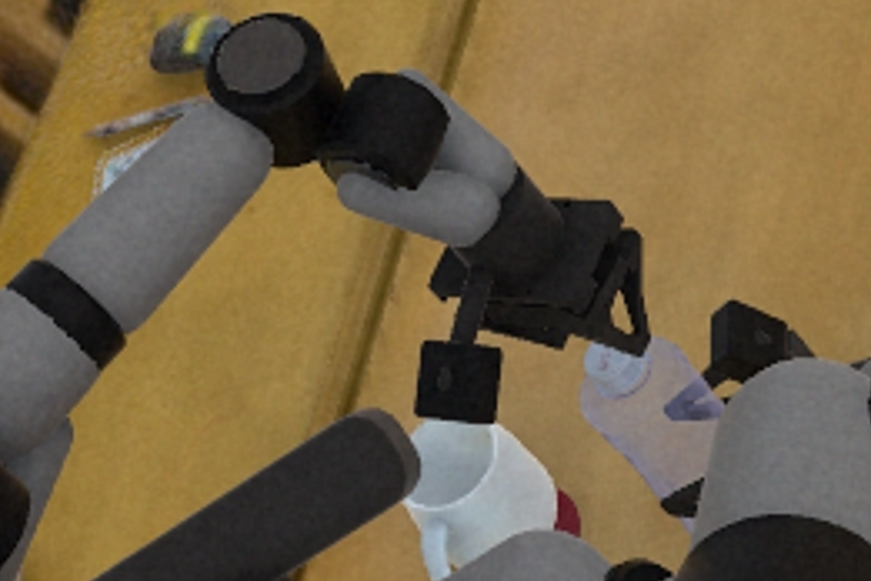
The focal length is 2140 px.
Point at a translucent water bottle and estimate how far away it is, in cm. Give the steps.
Location: (679, 435)
Edges: (614, 449), (703, 379)
Apparent size = √((703 - 614)² + (449 - 379)²) = 113 px
Actual size ≈ 6.7 cm
Depth = focal length × actual size / apparent size = 2140 × 6.7 / 113 = 126.9 cm
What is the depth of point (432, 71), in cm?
178.4
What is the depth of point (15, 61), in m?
2.038
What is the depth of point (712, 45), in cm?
170.0
